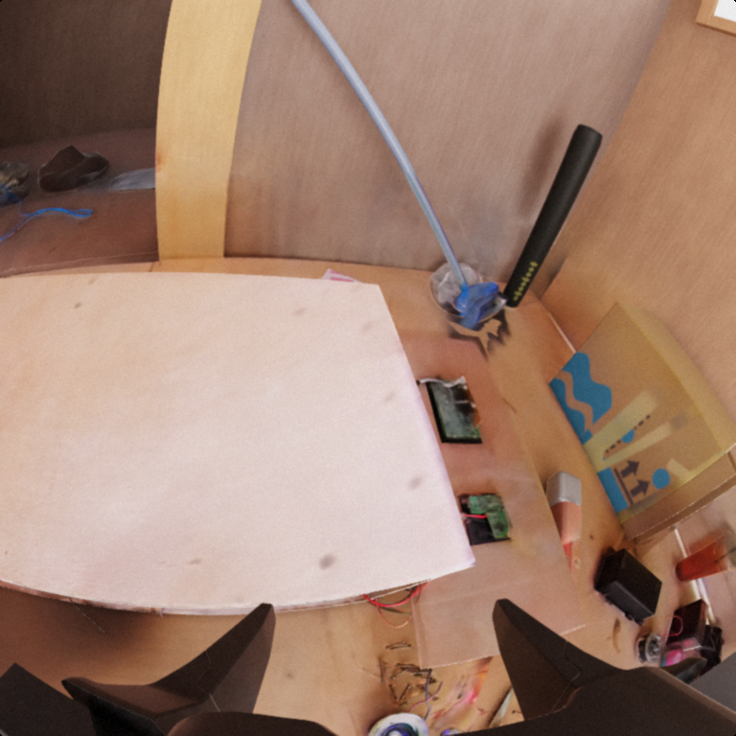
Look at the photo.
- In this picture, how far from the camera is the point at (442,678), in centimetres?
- 34.2 cm.
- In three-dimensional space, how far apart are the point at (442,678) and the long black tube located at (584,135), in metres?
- 1.030 m.
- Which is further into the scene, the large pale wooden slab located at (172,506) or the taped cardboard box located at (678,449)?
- The taped cardboard box.
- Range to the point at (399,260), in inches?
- 37.3 in.
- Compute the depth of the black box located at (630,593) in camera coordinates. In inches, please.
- 16.6 in.
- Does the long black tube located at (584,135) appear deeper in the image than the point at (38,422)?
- Yes.
